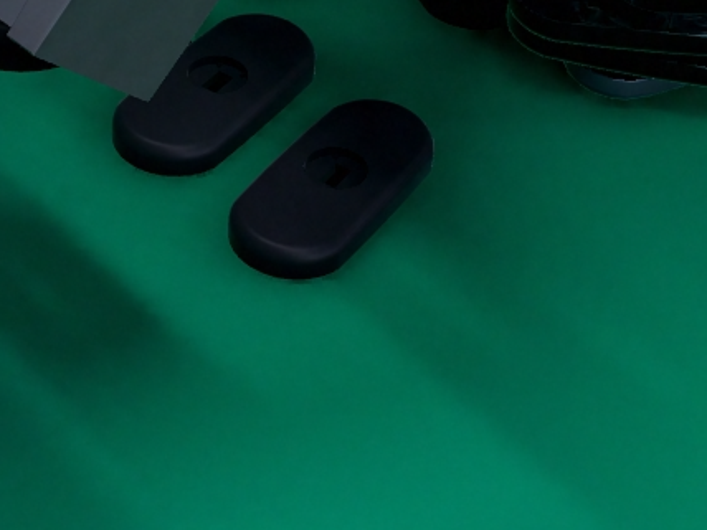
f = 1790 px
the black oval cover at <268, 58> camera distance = 12.3 in
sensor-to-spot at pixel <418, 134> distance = 11.8 in
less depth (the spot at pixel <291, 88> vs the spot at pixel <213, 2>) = The spot at pixel <213, 2>
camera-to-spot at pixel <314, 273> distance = 11.0 in
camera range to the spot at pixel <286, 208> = 11.2 in
